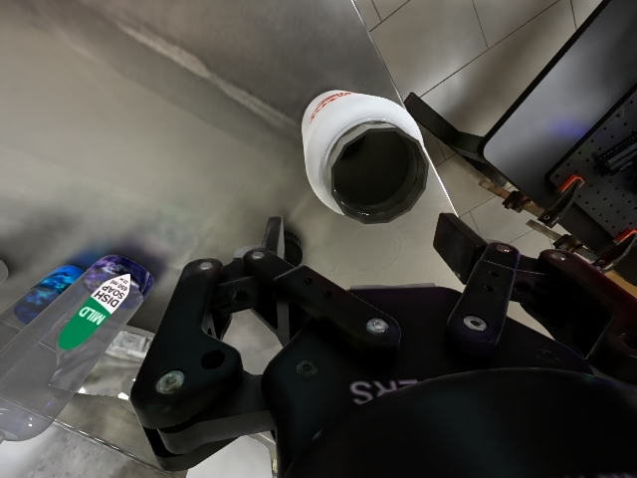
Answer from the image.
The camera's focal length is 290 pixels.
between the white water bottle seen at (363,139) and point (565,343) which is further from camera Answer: The white water bottle seen at (363,139).
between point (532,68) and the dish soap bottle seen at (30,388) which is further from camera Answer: Point (532,68).
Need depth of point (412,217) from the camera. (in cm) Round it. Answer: About 46 centimetres.
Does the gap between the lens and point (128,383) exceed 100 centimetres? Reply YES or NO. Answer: NO.
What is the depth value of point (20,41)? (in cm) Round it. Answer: About 33 centimetres.
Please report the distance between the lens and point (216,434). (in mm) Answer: About 70 millimetres.
